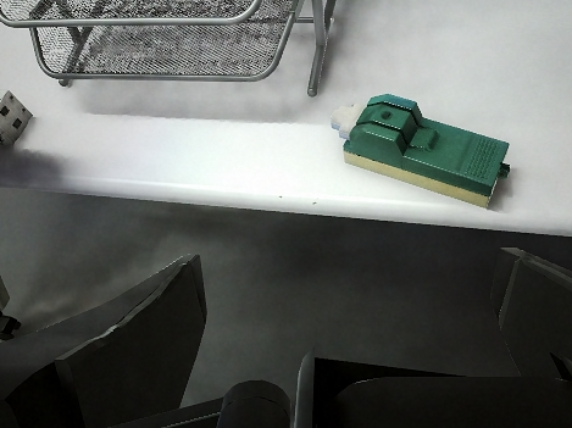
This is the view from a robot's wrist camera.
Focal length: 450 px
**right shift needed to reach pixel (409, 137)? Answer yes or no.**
Yes

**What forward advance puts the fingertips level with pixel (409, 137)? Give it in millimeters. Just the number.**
221

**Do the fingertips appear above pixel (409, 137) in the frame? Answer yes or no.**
No

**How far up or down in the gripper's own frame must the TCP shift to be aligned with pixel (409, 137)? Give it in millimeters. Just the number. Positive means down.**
+12

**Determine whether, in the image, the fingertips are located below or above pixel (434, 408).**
Above

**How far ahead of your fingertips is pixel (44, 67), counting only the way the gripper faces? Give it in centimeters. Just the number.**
34

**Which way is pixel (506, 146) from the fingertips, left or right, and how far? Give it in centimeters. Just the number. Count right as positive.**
+13

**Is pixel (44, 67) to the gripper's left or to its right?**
left

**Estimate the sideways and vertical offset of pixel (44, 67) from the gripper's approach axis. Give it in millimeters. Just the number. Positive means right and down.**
-268, -29

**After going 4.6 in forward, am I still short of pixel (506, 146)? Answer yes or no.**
Yes

